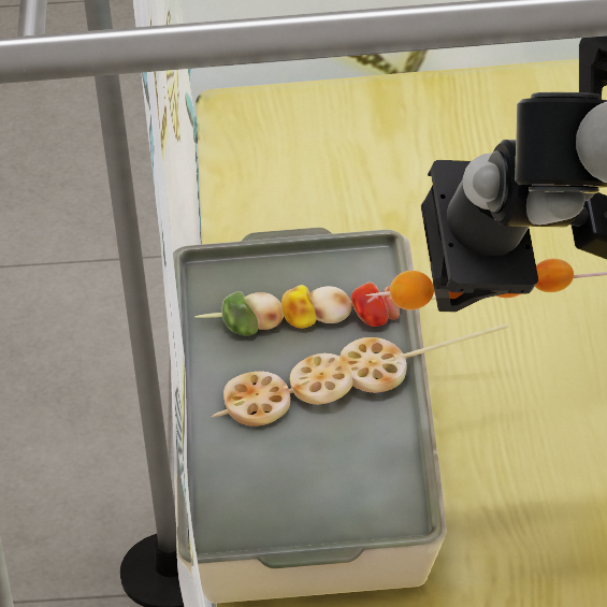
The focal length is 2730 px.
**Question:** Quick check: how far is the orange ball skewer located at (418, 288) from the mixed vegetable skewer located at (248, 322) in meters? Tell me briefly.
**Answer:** About 0.23 m.

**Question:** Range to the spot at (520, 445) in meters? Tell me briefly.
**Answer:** That's 2.17 m.

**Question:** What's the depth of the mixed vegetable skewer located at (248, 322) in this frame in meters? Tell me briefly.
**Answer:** Looks like 2.18 m.

